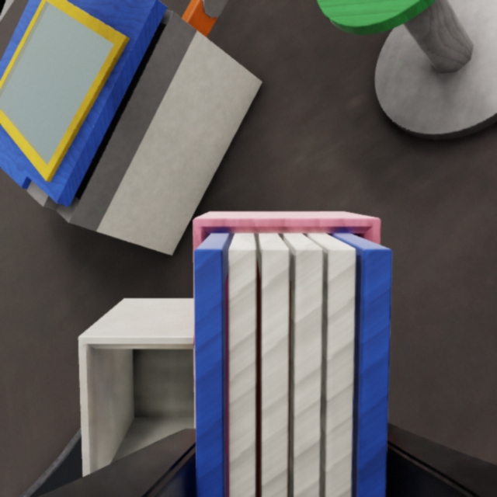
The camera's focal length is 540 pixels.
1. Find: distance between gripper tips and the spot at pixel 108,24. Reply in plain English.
About 339 mm straight-line.
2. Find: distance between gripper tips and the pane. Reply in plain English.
About 361 mm straight-line.
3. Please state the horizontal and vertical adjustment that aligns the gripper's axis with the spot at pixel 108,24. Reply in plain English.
The gripper should go 98 mm to the left and 164 mm up.
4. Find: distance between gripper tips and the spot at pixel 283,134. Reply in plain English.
About 320 mm straight-line.
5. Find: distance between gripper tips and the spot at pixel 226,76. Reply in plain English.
About 337 mm straight-line.
